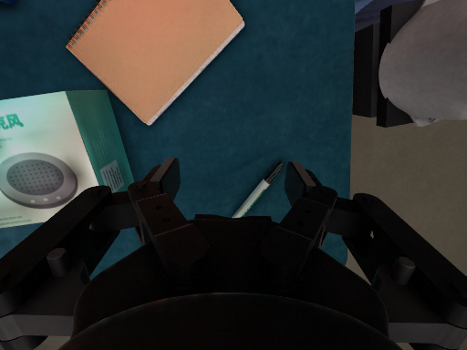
how far to the white marker at x=247, y=204 from the fingertips
Around 27.0 centimetres.
left or right of the gripper, the brown spiral notebook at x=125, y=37?
Left.
Say how far the tool tip is from pixel x=286, y=159.
Around 27.2 centimetres.
How far from the tips of my gripper is pixel x=181, y=61?
Around 26.0 centimetres.
what's the forward distance to the brown spiral notebook from the fingertips along the gripper's pointing direction
Around 23.8 centimetres.
Determine whether pixel x=268, y=43 is within 16 centimetres of the end-effector fingertips. True or false?
False.
